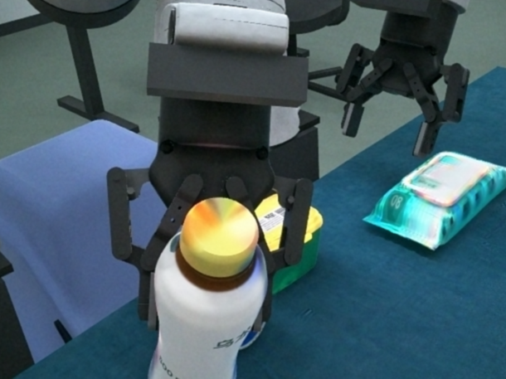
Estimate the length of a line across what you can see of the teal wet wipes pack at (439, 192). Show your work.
Physical span ≈ 8.9 cm
Edge pixels: (416, 168), (467, 222)
Span in pixels = √((467 - 416)² + (222 - 168)²) = 74 px
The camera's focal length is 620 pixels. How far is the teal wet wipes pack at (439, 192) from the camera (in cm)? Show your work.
Depth = focal length · physical span / span in pixels = 620 · 8.9 / 74 = 74.6 cm
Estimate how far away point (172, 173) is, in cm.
40.6
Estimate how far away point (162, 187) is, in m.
0.405
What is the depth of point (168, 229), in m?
0.399
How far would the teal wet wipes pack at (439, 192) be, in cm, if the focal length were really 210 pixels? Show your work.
Depth = focal length · physical span / span in pixels = 210 · 8.9 / 74 = 25.3 cm
